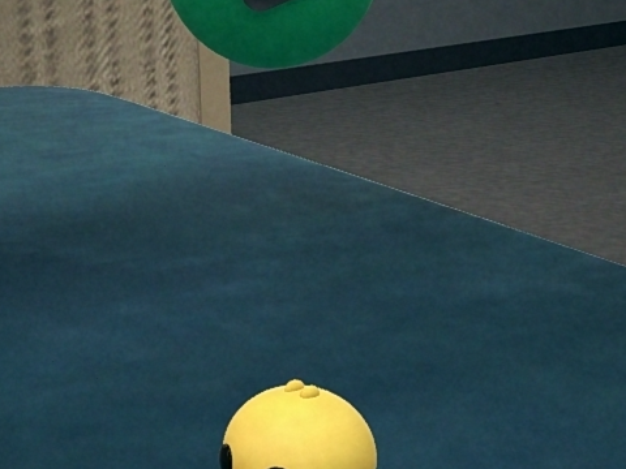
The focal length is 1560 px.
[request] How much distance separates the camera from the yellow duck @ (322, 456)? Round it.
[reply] 28 cm.
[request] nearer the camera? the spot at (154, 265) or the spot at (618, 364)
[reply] The spot at (618, 364).
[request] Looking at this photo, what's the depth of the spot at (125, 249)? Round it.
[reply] 49 cm.
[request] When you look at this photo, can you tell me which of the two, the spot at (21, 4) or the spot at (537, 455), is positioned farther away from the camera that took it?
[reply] The spot at (21, 4).
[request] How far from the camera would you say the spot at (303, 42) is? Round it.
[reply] 44 cm.
